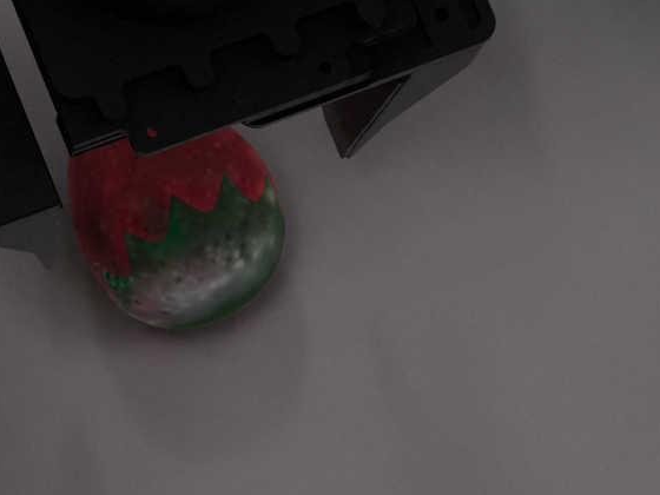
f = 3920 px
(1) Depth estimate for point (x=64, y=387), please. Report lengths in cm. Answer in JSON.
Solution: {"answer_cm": 94.6}
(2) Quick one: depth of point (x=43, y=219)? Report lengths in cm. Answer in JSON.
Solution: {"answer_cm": 85.6}
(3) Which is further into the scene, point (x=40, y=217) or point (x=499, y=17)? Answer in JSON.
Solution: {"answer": "point (x=499, y=17)"}
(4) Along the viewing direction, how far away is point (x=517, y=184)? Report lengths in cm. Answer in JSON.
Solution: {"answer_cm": 97.7}
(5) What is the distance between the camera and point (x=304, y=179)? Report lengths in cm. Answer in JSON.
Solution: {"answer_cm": 97.7}
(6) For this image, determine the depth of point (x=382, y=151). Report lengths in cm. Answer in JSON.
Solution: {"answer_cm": 98.1}
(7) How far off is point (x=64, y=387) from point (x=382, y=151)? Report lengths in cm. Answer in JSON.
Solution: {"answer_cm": 10.3}
